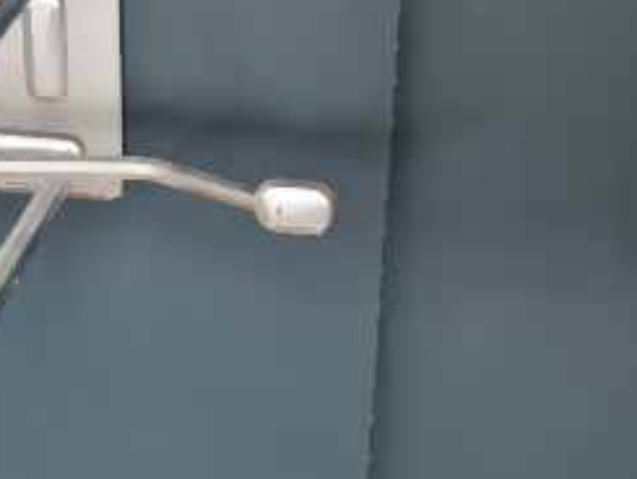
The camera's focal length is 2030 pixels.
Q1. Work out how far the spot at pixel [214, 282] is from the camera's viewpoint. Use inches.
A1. 11.1 inches

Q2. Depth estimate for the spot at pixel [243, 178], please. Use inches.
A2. 10.8 inches

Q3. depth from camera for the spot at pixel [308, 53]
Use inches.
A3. 10.4 inches

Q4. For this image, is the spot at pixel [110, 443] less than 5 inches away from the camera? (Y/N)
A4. N

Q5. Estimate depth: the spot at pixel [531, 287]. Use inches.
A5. 10.9 inches

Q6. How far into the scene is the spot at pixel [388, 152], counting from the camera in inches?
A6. 10.6 inches

